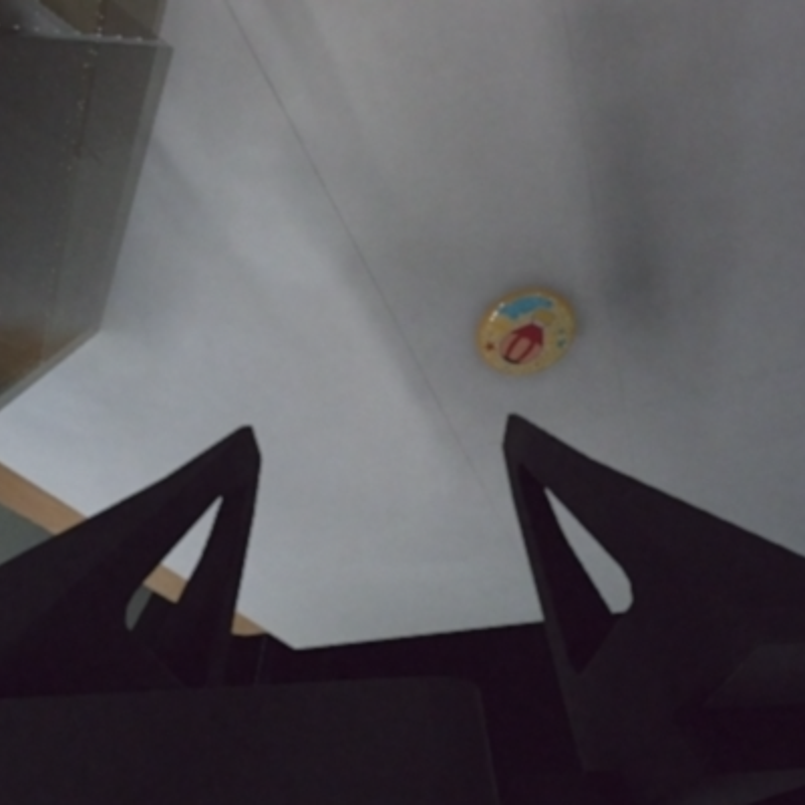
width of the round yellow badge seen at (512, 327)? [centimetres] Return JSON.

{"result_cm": 4}

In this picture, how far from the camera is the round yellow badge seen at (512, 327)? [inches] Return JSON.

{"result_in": 7}

